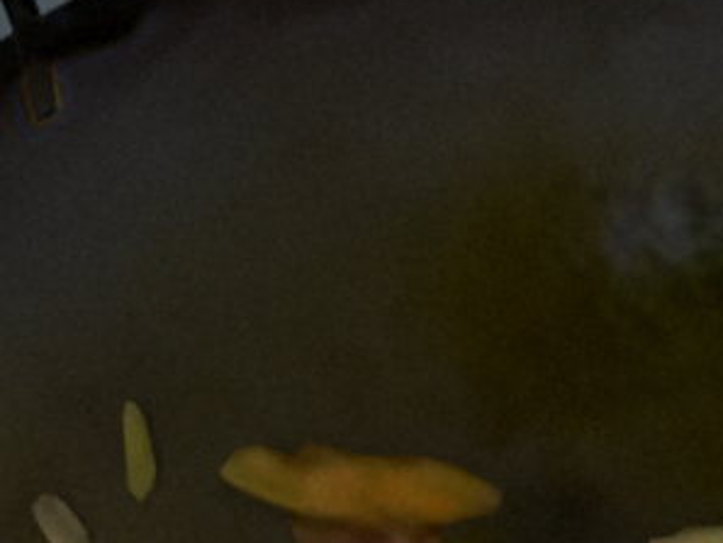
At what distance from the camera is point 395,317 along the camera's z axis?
123 millimetres

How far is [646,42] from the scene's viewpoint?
11.2 cm

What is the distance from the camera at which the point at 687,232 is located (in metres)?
0.11

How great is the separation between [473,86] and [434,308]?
0.171 feet

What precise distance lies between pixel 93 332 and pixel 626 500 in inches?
5.18

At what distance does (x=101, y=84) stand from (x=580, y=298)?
0.13 m

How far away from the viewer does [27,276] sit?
0.12m

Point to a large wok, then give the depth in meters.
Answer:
[283, 147], 0.124 meters

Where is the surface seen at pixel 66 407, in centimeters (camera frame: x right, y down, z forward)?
(-7.2, 2.9, 11.7)

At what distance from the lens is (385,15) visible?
12.2 centimetres

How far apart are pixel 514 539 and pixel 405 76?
4.34 inches

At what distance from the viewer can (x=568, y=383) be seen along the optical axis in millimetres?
116

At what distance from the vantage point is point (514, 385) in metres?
0.12

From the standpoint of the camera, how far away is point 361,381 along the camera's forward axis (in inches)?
4.80

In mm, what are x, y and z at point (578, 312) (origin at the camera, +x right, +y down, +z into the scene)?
(49, 9, 117)
